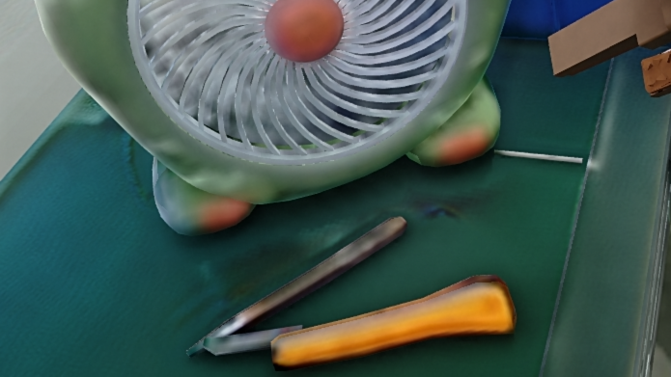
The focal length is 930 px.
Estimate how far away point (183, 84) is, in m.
0.55
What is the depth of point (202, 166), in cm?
54.6
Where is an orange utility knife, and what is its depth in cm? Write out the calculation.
Location: (414, 324)
Edge pixels: (211, 352), (512, 301)
Apparent size = sqrt((512 - 211)^2 + (352 - 301)^2) = 305 px
Physical size ≈ 16.6 cm
Distance = focal length * physical size / apparent size = 930 * 16.6 / 305 = 50.6 cm
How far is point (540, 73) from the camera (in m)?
0.66
